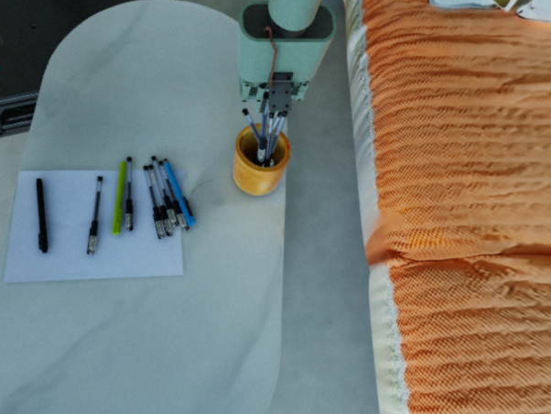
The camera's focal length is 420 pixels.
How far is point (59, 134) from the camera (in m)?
0.808
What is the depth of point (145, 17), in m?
0.923
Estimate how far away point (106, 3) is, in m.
1.037
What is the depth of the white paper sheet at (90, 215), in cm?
80.5
